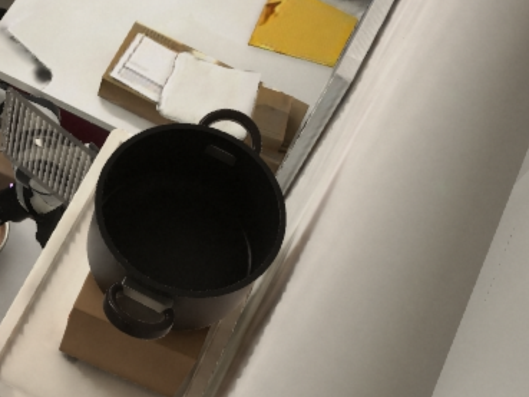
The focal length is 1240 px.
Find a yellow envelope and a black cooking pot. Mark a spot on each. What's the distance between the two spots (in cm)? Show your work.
Yellow envelope: at (297, 19), depth ≈ 308.0 cm
Black cooking pot: at (167, 191), depth ≈ 169.9 cm
Difference in the image plane ≈ 57.3 cm
Depth difference = 308.0 - 169.9 = 138.1 cm
Distance = √(difference in the image plane² + depth difference²) = √(57.3² + 138.1²) = 149.5 cm
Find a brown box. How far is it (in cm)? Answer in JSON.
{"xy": [109, 93], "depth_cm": 285.7}
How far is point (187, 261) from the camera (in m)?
1.659
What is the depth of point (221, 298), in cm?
152.9
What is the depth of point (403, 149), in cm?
106.0
